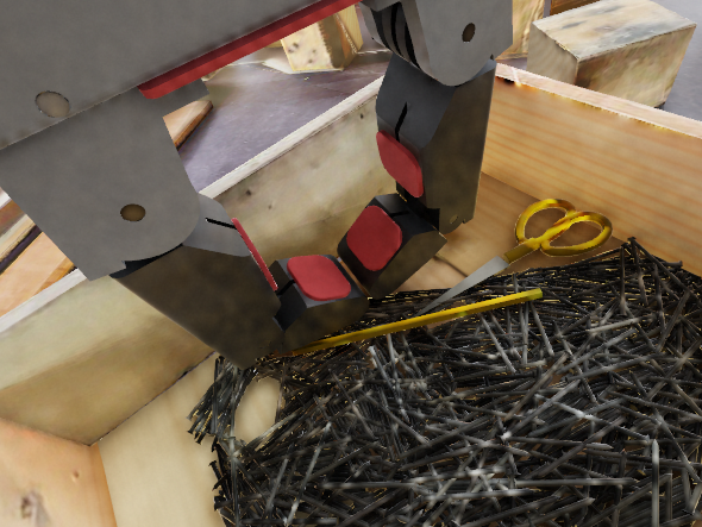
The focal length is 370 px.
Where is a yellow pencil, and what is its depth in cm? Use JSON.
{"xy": [493, 302], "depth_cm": 21.1}
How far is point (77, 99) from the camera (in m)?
0.078
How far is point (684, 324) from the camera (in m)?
0.189
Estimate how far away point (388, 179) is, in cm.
25.9
